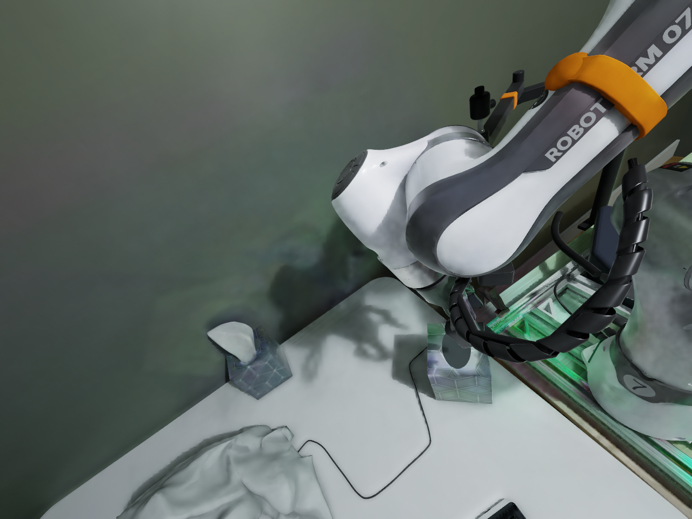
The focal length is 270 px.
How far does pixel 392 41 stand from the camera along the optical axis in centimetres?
63.5

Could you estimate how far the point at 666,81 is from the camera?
150mm

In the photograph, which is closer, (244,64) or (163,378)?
(244,64)

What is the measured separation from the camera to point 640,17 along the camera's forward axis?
13.9 cm

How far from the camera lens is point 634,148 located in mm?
1516

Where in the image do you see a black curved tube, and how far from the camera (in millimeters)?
(558, 242), 702 millimeters

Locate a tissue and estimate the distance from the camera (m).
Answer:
(238, 341), 0.670 m

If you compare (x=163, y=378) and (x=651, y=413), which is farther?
(x=163, y=378)

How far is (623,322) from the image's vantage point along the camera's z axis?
491mm

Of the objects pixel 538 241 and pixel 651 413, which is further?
pixel 538 241

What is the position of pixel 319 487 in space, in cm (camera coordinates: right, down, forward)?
(-5.3, 45.9, 54.7)

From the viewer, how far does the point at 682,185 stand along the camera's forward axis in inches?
10.98

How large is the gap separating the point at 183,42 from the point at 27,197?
374mm

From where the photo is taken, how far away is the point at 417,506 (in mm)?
490

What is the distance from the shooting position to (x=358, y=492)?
533mm

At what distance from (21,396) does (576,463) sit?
1.106 meters

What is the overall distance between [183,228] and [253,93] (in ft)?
1.056

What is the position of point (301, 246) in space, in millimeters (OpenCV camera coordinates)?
(-124, -37, 764)

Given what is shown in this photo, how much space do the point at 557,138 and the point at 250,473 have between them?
0.697 metres
